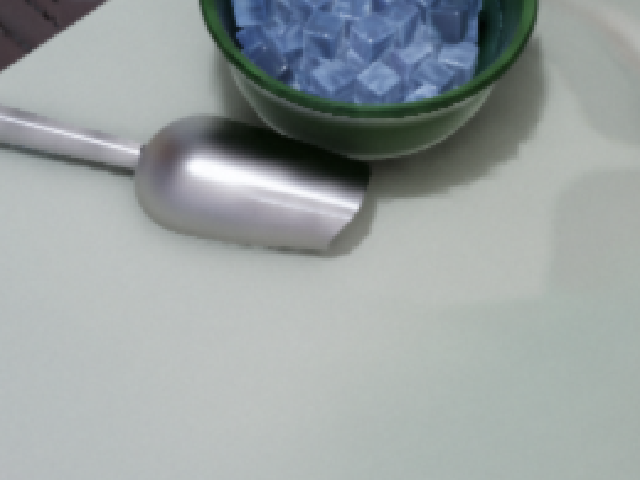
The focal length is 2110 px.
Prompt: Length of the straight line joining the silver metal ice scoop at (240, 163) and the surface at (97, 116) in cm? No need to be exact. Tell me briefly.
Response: 10 cm or so.

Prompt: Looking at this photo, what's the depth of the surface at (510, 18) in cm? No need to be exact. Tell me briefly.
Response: Estimated at 111 cm.

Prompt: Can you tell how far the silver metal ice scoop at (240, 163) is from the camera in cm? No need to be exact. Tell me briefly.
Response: About 106 cm.

